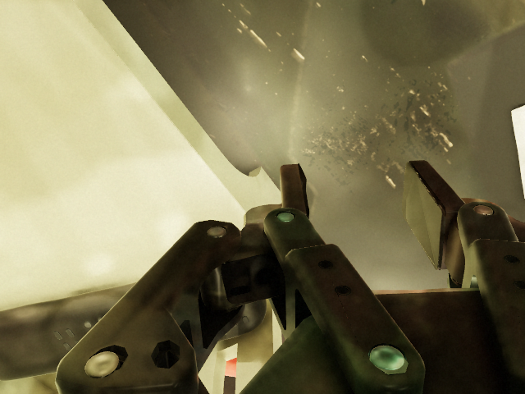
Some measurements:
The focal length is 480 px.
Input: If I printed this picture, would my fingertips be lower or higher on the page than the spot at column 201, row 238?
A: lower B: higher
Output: B
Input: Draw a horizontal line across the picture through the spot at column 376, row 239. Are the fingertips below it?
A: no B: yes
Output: A
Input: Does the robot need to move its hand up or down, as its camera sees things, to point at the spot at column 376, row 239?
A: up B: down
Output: B
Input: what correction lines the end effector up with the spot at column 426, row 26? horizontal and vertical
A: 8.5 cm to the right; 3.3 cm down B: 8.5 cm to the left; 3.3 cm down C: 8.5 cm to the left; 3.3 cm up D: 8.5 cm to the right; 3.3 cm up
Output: D
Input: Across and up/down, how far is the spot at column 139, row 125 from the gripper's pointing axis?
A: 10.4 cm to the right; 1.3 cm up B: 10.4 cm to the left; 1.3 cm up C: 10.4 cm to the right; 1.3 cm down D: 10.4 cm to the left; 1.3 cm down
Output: D
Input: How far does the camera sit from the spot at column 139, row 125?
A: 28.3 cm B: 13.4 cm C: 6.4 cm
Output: A
